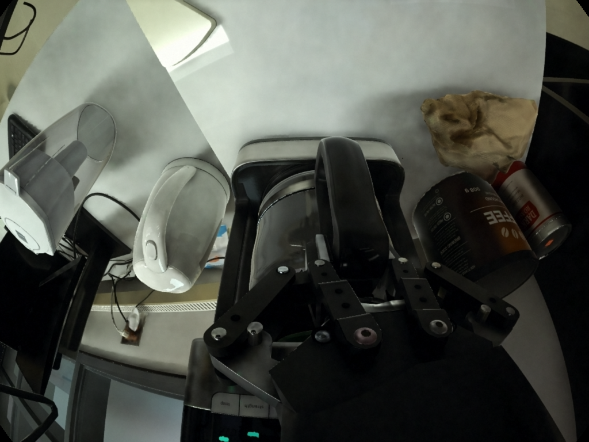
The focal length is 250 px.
Is the coffee tub at x=446, y=214 on the gripper's right or left side?
(A) right
(B) left
Answer:
A
Gripper needs to face the crumpled brown paper bag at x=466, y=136. What's the shift across and up/down?
(A) right by 5.9 inches, then up by 3.5 inches
(B) right by 5.9 inches, then down by 3.5 inches
(C) left by 5.9 inches, then down by 3.5 inches
(D) left by 5.9 inches, then up by 3.5 inches
Answer:
A
how much sideways and how much vertical for the gripper to target the water filter pitcher at x=57, y=162
(A) left by 15.0 inches, then up by 2.9 inches
(B) left by 15.0 inches, then down by 2.9 inches
(C) right by 15.0 inches, then down by 2.9 inches
(D) right by 15.0 inches, then up by 2.9 inches
Answer:
A
In which direction and by how much should the end effector translate sideways to align with the white electric kettle at x=160, y=239?
(A) left by 8.5 inches
(B) right by 8.5 inches
Answer:
A
how far till the fingertips are even with the white electric kettle at x=160, y=239
(A) 4.4 inches
(B) 2.3 inches
Answer:
A
Along the gripper's pointing direction, how far is the fingertip plane from the crumpled brown paper bag?
(A) 3.2 inches
(B) 1.7 inches
(C) 11.6 inches
(D) 6.1 inches
Answer:
A
